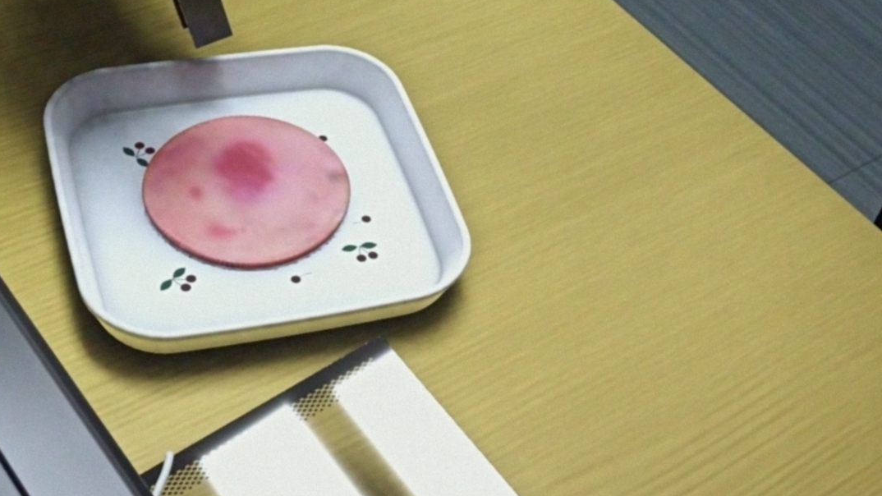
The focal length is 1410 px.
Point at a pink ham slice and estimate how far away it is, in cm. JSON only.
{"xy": [275, 196], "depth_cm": 56.6}
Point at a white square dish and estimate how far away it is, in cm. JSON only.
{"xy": [96, 117], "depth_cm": 58.7}
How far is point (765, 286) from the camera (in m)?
0.580
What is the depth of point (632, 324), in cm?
55.6
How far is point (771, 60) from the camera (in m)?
1.912
